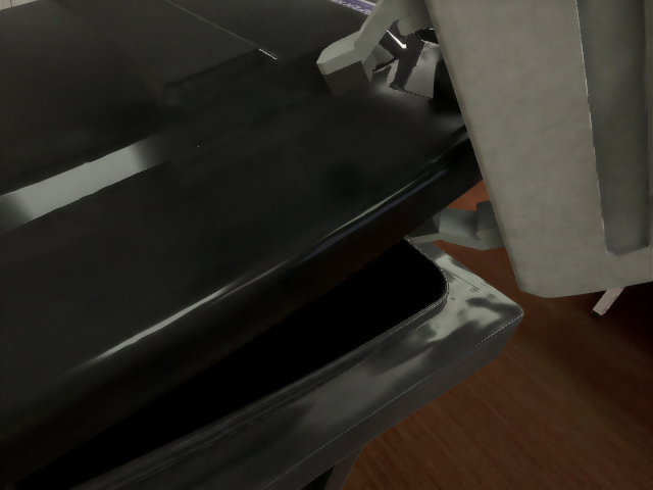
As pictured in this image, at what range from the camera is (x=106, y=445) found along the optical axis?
80.3cm

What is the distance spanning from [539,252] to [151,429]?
0.896 meters

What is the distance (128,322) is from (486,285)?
0.349 metres

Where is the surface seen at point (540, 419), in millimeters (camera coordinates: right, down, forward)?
(811, 660, 1584)

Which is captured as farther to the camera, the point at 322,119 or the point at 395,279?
the point at 395,279

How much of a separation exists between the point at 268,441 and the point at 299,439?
1.7 centimetres

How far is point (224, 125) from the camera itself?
19.2cm

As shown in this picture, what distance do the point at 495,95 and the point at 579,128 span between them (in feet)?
0.105

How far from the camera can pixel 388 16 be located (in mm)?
140

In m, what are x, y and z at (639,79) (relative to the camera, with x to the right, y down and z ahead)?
(0.099, -0.052, 0.132)

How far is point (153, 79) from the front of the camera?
0.654 ft

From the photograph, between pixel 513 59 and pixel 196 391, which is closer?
pixel 513 59

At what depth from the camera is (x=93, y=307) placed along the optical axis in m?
0.139

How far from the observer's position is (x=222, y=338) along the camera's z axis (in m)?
0.151

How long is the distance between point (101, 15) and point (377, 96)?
19.7 centimetres

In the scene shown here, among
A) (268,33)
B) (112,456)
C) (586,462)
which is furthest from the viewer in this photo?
(586,462)

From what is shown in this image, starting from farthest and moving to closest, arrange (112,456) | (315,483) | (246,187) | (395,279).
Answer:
(112,456) → (395,279) → (315,483) → (246,187)

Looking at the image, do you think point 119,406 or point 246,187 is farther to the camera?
point 246,187

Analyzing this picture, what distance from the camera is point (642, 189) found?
159 millimetres

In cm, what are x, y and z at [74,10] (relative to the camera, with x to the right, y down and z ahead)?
(-17.2, -16.0, 28.6)

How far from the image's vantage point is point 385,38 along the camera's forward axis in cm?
23.7

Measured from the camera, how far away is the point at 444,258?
429 mm

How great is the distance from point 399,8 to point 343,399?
8.40 inches
